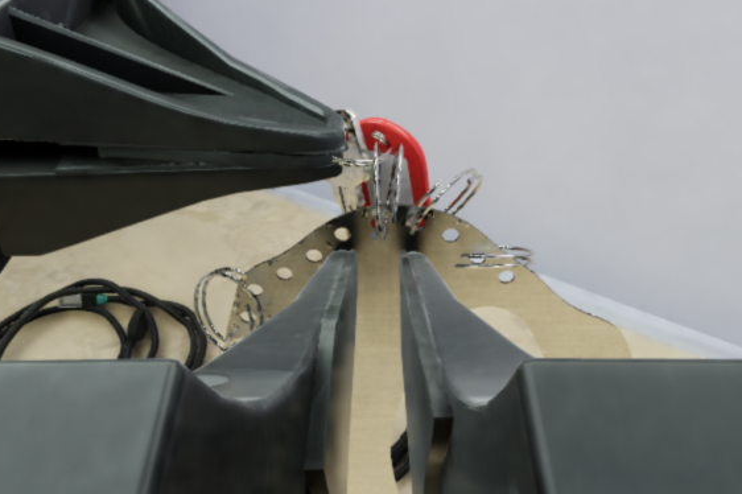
Seen from the camera, point (231, 99) lies at a depth of 14.7 cm.
To line up with point (231, 99), the gripper must shift left.
Right now, point (359, 135) is 2.4 cm from the gripper tips.
